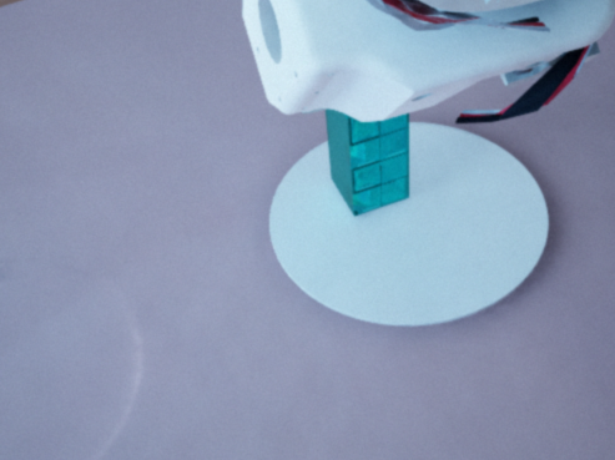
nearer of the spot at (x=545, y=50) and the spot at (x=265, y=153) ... spot at (x=545, y=50)
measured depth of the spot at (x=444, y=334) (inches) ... 10
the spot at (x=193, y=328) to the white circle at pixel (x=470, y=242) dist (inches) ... 4
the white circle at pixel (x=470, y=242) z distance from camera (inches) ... 11
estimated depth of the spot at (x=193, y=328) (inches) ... 10
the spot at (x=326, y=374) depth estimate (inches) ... 10
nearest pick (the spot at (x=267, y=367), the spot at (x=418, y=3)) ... spot at (x=418, y=3)
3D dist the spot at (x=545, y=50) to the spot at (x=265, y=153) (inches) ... 6
